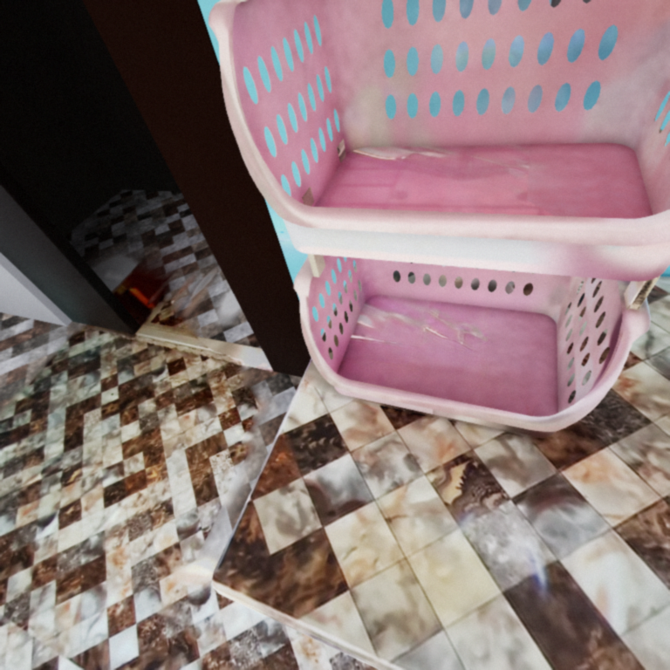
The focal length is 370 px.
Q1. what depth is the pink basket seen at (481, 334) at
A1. Roughly 55.6 cm.

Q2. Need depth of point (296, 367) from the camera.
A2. Roughly 123.3 cm.

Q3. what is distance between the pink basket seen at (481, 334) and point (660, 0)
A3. Roughly 37.3 cm.

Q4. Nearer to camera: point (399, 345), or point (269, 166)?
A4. Point (269, 166).

